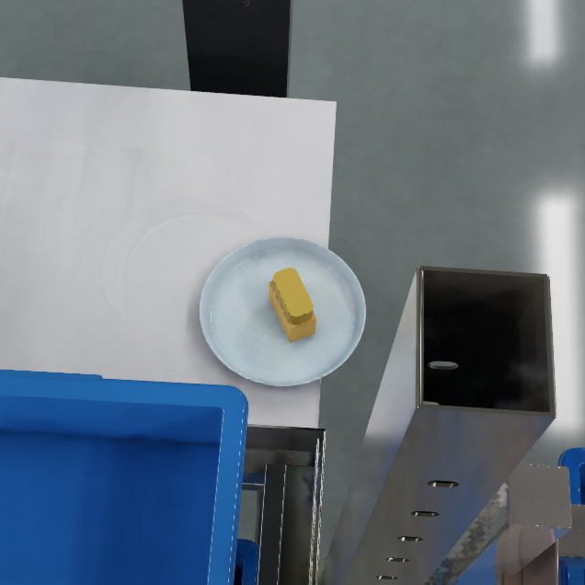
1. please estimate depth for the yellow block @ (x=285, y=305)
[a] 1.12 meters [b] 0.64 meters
a
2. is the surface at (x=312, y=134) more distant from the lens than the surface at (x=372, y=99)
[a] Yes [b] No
b
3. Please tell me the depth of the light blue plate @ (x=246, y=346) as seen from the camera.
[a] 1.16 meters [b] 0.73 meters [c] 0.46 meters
a
